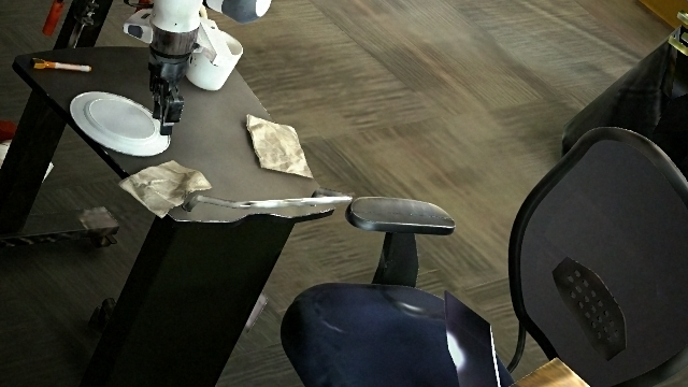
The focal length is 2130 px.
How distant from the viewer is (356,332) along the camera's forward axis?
4034 millimetres

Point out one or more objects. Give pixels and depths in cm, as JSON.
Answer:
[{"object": "beige paper napkin", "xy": [157, 198], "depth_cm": 365.9}, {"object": "white plate", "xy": [134, 135], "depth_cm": 378.1}]

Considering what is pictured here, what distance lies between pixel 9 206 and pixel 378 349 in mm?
939

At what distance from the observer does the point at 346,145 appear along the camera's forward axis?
5.63 meters

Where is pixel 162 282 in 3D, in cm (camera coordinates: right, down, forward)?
(-32.3, 15.8, 378.9)

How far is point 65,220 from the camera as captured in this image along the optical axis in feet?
15.31

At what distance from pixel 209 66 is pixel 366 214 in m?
0.42

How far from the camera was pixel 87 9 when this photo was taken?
4084mm

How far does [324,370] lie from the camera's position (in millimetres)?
3932

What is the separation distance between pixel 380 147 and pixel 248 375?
1.25 metres

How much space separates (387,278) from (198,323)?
0.47 meters

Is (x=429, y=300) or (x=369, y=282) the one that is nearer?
(x=429, y=300)

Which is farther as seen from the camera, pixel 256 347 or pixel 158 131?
pixel 256 347

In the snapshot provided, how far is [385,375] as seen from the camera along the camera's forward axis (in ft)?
12.98

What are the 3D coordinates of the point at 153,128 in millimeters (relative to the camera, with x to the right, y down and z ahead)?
(-344, -117, 3829)

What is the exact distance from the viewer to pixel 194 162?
3819 millimetres

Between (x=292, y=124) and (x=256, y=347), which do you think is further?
(x=292, y=124)

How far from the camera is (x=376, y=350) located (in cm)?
400.9
